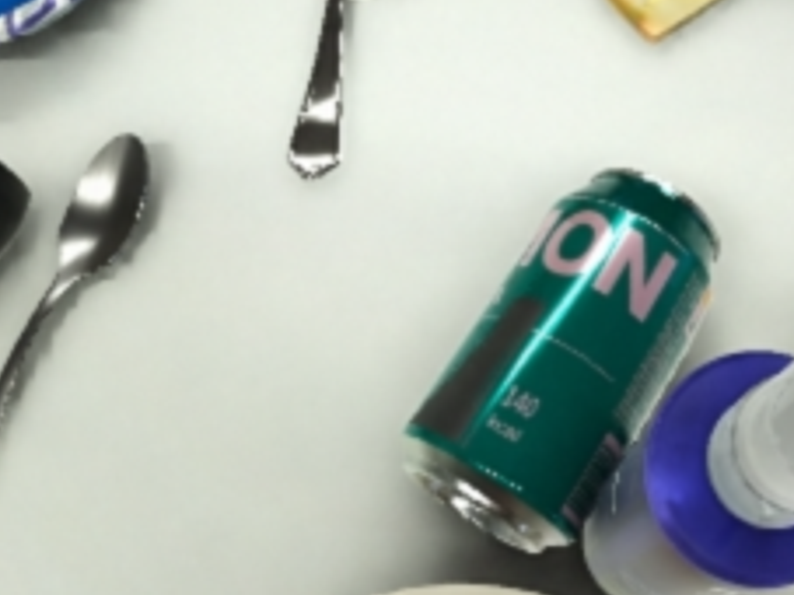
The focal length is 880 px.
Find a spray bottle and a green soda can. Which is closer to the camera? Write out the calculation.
Spray bottle: at (680, 519), depth: about 16.5 cm
Green soda can: at (557, 404), depth: about 25.1 cm
Comparison: 16.5 < 25.1
Closer to the camera: spray bottle
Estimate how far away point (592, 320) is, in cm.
26.1
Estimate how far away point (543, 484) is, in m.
0.245
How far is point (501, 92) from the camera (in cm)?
37.1
